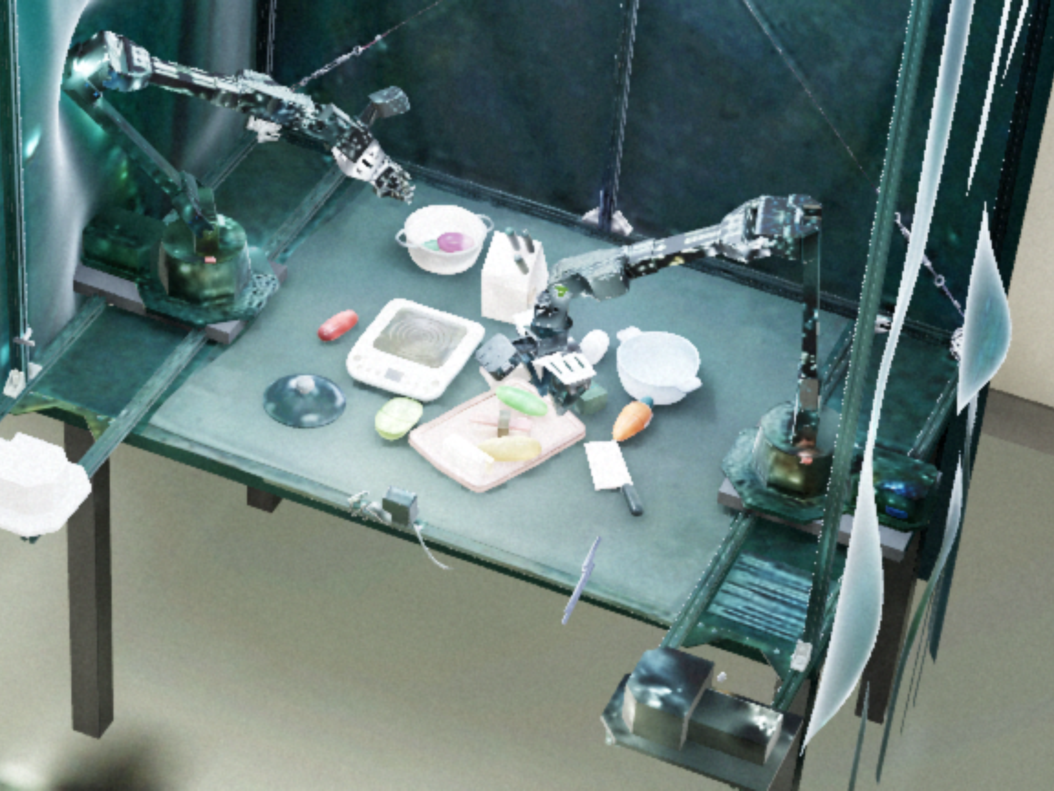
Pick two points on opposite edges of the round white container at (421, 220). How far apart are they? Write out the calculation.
Actual size ≈ 12.5 cm
Edge pixels: (409, 217), (477, 255)
Size in pixels = √((477 - 409)² + (255 - 217)²) = 78 px
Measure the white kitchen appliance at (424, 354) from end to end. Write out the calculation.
Actual size ≈ 16.0 cm
Edge pixels: (362, 333), (462, 367)
Size in pixels = √((462 - 362)² + (367 - 333)²) = 106 px
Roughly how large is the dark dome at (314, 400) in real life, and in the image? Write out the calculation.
Actual size ≈ 11.6 cm
Edge pixels: (263, 400), (345, 400)
Size in pixels = 345 - 263 = 82 px
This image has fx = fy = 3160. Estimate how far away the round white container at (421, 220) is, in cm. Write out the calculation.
Distance = focal length · actual size / size in pixels = 3160 · 12.5 / 78 = 506.4 cm
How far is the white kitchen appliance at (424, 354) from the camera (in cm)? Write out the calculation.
Distance = focal length · actual size / size in pixels = 3160 · 16.0 / 106 = 477.0 cm
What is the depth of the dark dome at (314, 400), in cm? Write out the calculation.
Distance = focal length · actual size / size in pixels = 3160 · 11.6 / 82 = 447.0 cm
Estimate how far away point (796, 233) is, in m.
4.14
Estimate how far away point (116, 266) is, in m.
4.69
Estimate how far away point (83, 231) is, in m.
4.68
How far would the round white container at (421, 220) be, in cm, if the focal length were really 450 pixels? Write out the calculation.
Distance = focal length · actual size / size in pixels = 450 · 12.5 / 78 = 72.1 cm
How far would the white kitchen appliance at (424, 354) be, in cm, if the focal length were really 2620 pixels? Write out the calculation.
Distance = focal length · actual size / size in pixels = 2620 · 16.0 / 106 = 395.5 cm
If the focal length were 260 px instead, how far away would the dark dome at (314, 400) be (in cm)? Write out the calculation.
Distance = focal length · actual size / size in pixels = 260 · 11.6 / 82 = 36.8 cm
